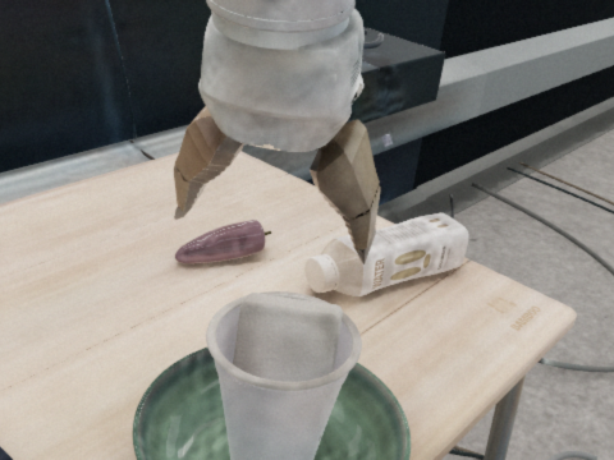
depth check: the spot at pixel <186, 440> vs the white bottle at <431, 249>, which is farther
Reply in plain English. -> From the camera's viewpoint, the farther of the spot at pixel <186, 440> and the white bottle at <431, 249> is the white bottle at <431, 249>.
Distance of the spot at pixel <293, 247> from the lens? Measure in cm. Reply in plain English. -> The distance from the camera to the spot at pixel <293, 247> is 88.7 cm.
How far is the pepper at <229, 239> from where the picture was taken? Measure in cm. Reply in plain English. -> The pepper at <229, 239> sits 83.0 cm from the camera.
